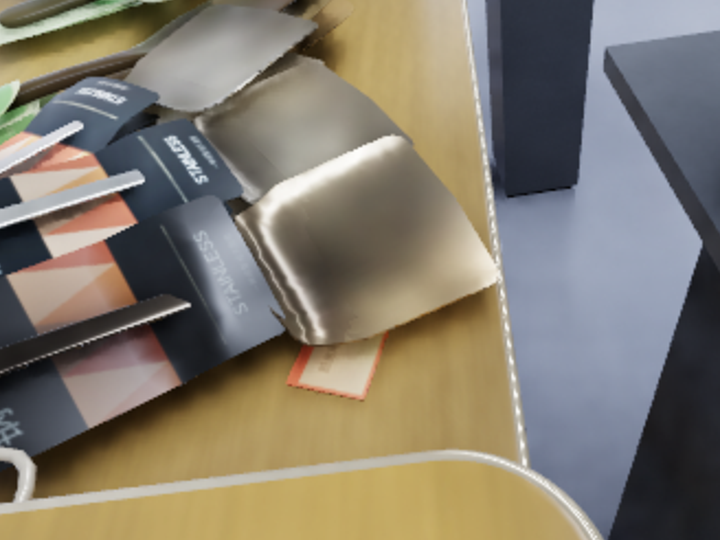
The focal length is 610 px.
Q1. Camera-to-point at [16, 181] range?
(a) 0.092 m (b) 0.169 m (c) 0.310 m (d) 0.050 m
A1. (c)

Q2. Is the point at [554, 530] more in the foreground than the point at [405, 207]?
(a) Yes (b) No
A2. (a)

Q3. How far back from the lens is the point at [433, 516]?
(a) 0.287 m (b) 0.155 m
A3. (b)

